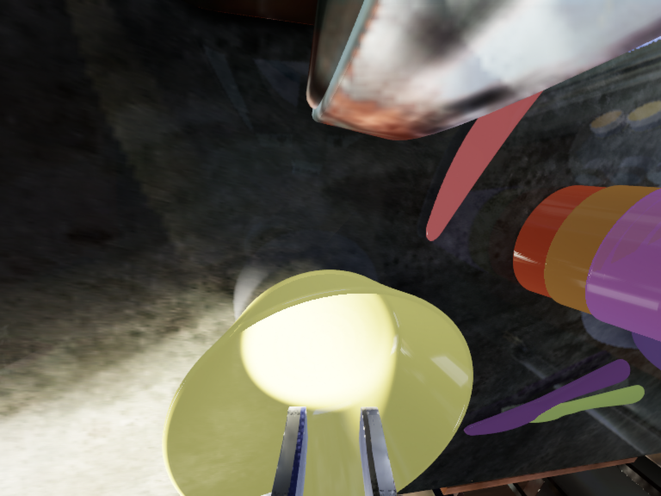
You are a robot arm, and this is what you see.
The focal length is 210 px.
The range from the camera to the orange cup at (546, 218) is 12.4 centimetres.
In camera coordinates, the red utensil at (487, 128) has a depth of 10.5 centimetres.
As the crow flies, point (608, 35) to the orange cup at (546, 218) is 15.6 centimetres.
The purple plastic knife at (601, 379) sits 19.0 centimetres from the camera.
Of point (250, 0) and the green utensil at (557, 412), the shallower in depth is point (250, 0).
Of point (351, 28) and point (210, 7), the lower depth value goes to point (351, 28).
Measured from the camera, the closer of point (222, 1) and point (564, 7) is point (564, 7).
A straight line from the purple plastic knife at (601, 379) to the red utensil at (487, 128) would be 26.2 centimetres long.
